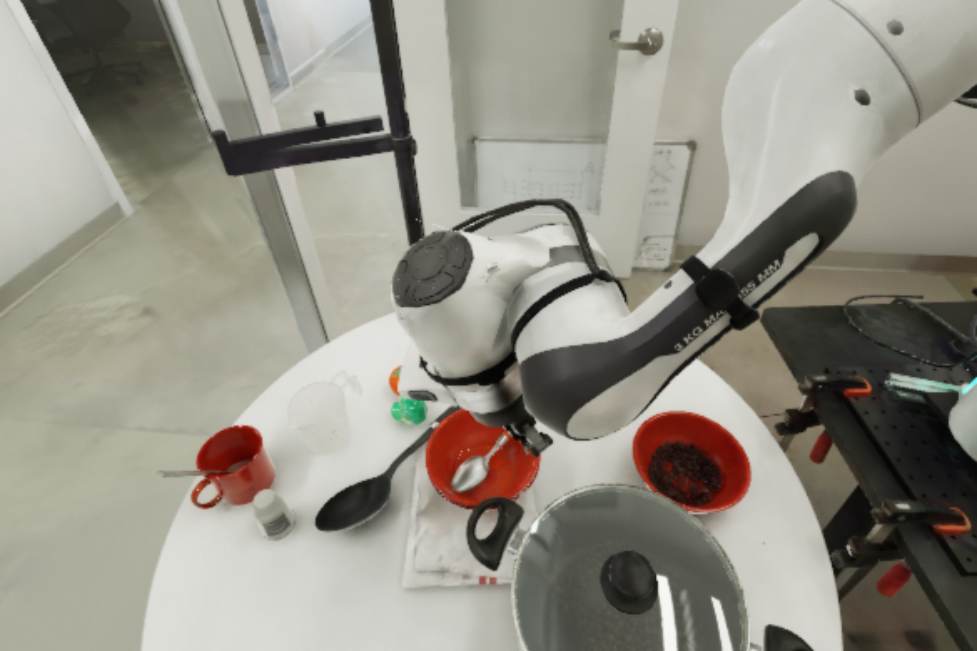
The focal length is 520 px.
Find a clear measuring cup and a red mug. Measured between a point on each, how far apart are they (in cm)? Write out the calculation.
Clear measuring cup: at (313, 413), depth ≈ 83.6 cm
Red mug: at (216, 448), depth ≈ 75.2 cm
Offset in the image plane ≈ 11.3 cm
Depth offset = 83.6 − 75.2 = 8.4 cm
Distance = √(offset in the image plane² + depth offset²) = √(11.3² + 8.4²) = 14.1 cm
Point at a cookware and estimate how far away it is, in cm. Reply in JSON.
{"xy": [657, 645], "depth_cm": 49.8}
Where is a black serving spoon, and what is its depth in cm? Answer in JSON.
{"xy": [356, 501], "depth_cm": 74.3}
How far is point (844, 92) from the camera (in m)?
0.295
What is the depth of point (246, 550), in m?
0.695
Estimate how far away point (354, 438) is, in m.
0.831
